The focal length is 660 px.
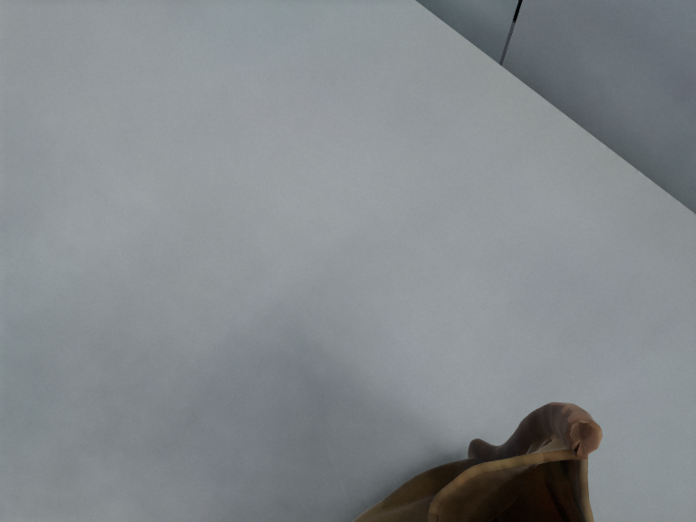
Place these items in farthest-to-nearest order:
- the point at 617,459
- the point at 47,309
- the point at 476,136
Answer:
1. the point at 476,136
2. the point at 47,309
3. the point at 617,459

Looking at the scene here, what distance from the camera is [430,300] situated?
1.338 ft

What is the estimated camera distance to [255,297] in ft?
1.345

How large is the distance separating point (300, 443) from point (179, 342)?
0.315 feet

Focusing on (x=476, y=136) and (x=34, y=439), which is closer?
(x=34, y=439)

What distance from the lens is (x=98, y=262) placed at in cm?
42.0

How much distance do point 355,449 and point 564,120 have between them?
26.3 centimetres

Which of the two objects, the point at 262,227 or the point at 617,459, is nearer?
the point at 617,459

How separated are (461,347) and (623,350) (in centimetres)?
9.7

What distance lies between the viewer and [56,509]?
36.7 centimetres

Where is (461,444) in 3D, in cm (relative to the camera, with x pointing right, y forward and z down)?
(6.5, 37.7, 10.5)

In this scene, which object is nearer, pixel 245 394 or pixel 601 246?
pixel 245 394

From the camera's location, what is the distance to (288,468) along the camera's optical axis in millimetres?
374

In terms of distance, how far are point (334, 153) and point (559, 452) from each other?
0.298m

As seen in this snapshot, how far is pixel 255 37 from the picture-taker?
18.91 inches

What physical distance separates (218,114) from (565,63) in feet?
0.824

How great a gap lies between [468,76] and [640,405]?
246 millimetres

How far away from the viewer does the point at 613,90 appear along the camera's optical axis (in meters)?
0.454

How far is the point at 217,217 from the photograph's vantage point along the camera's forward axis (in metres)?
0.430

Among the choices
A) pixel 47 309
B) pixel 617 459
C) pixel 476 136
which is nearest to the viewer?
pixel 617 459

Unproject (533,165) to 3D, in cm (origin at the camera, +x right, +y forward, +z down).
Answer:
(12.4, 44.0, -6.4)

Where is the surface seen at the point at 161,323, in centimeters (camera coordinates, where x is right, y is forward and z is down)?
(-11.5, 40.5, 3.8)

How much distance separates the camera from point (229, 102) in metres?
0.461
